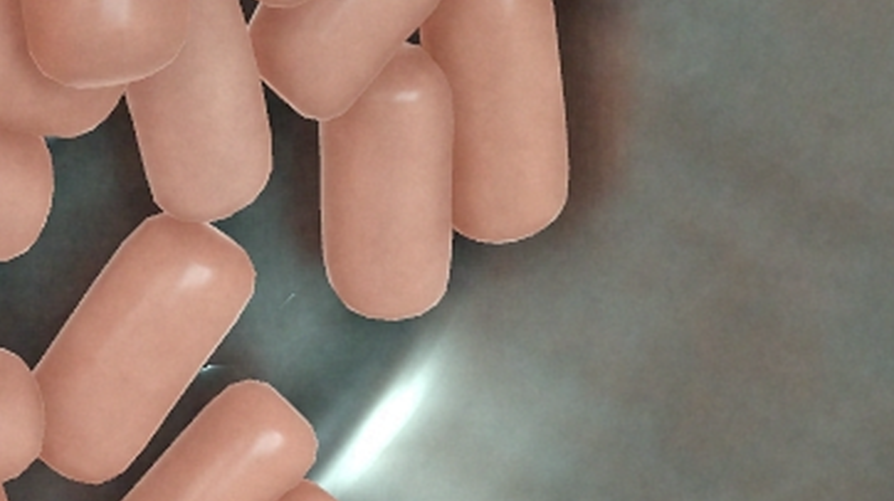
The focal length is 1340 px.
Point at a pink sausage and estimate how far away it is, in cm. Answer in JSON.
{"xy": [371, 183], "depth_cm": 18.3}
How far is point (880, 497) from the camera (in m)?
0.177
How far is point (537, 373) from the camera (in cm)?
20.7
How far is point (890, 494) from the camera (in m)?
0.176
